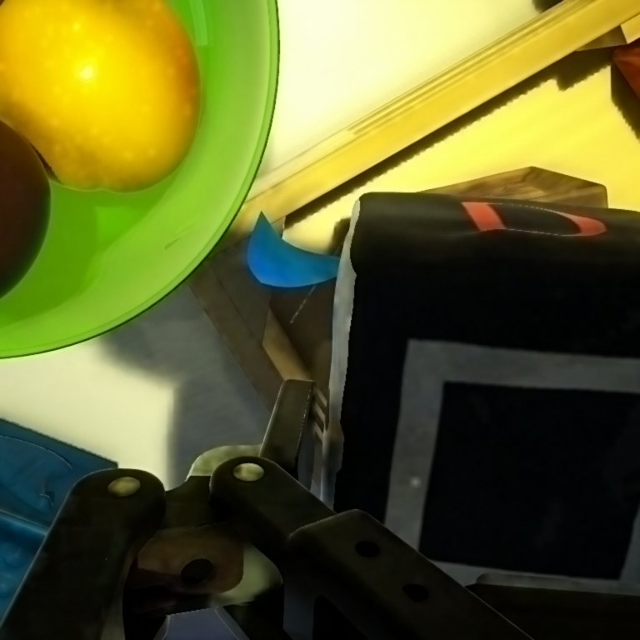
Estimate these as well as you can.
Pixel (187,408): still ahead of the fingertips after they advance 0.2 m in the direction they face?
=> no
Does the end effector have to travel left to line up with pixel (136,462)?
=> yes
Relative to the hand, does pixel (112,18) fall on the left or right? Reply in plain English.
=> Left, that's it.
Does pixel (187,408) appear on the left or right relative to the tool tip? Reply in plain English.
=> Left!
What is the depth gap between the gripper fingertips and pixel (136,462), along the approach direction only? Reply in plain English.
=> Roughly 0.083 m.
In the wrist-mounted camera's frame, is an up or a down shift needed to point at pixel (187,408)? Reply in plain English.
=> The answer is down.
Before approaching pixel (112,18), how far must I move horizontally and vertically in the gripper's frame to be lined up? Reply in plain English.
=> It's 0.098 m left and 0.087 m up.
